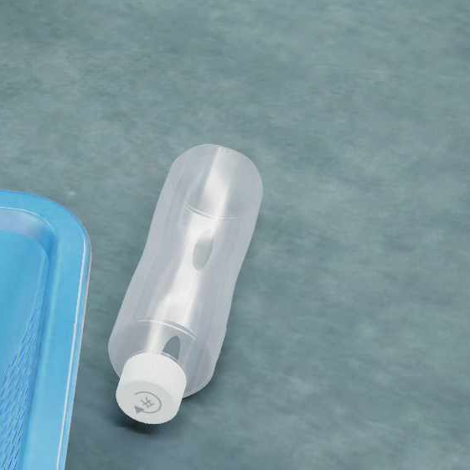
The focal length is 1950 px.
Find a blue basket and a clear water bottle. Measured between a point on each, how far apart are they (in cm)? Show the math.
Blue basket: pixel (13, 412), depth ≈ 89.7 cm
Clear water bottle: pixel (178, 265), depth ≈ 98.4 cm
Difference in the image plane ≈ 10.4 cm
Depth difference = 98.4 − 89.7 = 8.7 cm
Distance = √(difference in the image plane² + depth difference²) = √(10.4² + 8.7²) = 13.6 cm
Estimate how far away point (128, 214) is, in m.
1.089
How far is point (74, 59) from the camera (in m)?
1.191
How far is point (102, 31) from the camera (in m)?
1.214
